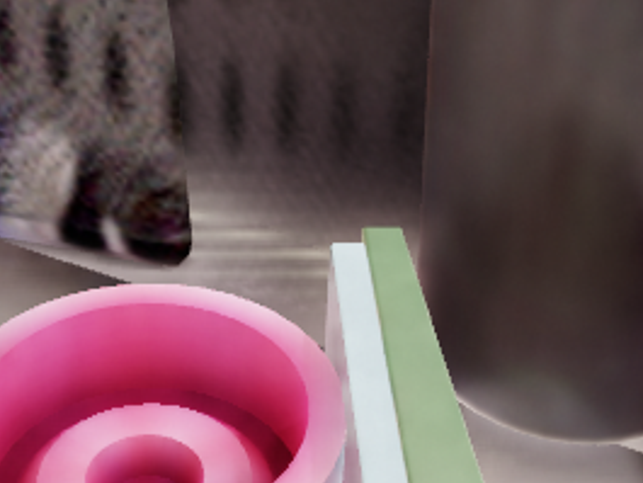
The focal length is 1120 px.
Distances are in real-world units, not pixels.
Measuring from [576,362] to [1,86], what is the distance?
0.326ft

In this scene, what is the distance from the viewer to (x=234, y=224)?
185 mm

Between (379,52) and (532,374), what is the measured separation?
50 millimetres

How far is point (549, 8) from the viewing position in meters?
0.130

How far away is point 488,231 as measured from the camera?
15.2cm

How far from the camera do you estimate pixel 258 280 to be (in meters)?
0.189

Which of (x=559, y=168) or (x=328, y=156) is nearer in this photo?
(x=559, y=168)

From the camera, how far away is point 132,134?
18.0cm

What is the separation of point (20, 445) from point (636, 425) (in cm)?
9.8

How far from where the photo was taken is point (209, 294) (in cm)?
10.3

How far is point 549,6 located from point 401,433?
67 mm

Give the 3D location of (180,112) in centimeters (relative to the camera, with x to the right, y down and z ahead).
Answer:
(-2.2, -2.0, 17.7)

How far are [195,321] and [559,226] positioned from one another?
0.061 metres

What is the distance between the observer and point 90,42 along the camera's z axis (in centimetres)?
17.2

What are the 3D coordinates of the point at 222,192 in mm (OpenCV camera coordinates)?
(-16, -8, 182)

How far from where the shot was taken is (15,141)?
0.186m

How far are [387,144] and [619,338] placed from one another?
0.042 meters

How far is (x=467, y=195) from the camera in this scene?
0.152 metres

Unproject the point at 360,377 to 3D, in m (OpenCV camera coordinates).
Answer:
(0.003, 0.010, 0.087)
